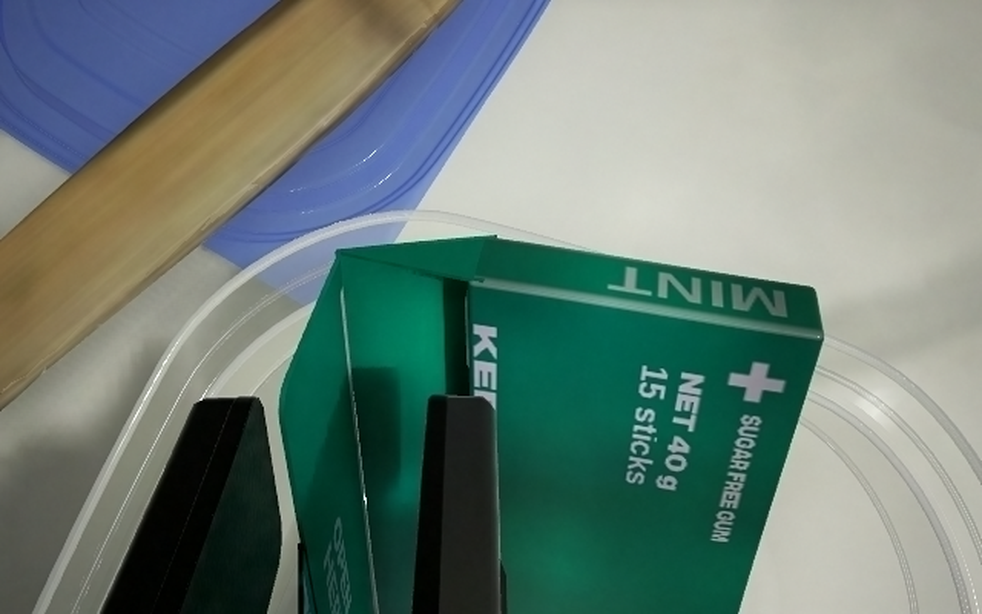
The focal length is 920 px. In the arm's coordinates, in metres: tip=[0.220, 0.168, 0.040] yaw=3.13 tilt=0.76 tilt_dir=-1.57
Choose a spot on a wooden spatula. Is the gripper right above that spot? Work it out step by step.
Wooden spatula: at (189, 188)
Spot straight below the gripper: (396, 482)
Error right in the image: about -0.044 m
Error up in the image: about 0.054 m
Image right, in the arm's axes = (cos(yaw), sin(yaw)) = (cos(3.13), sin(3.13)) = (-1.000, 0.012)
Image up, in the arm's axes = (-sin(yaw), cos(yaw)) = (-0.012, -1.000)
Move = error right * image right + error up * image up = -0.044 * (-1.000, 0.012) + 0.054 * (-0.012, -1.000) = (0.043, -0.055) m
New position = tip + move = (0.220, 0.168) + (0.043, -0.055) = (0.263, 0.113) m
Distance to move = sqrt(0.043^2 + (-0.055)^2) = 0.070 m
Lined up (within 0.02 m)? 0.070 >= 0.02, so no
